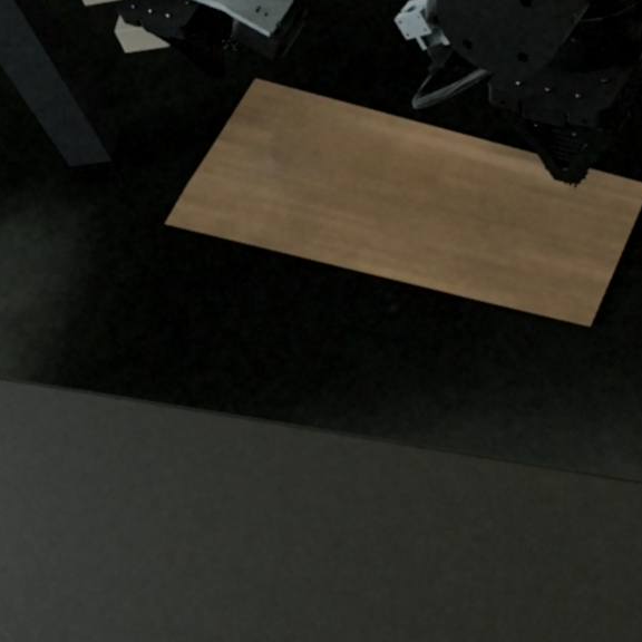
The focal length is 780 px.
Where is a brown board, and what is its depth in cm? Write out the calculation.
Position in the image: (352, 158)
Endpoints: (209, 151), (621, 251)
Apparent size = √((621 − 209)² + (251 − 151)²) = 424 px
True size ≈ 33.3 cm
Distance from the camera = focal length × true size / apparent size = 780 × 33.3 / 424 = 61.3 cm
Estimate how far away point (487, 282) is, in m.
0.53
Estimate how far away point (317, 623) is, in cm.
26.7
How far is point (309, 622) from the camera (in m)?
0.27
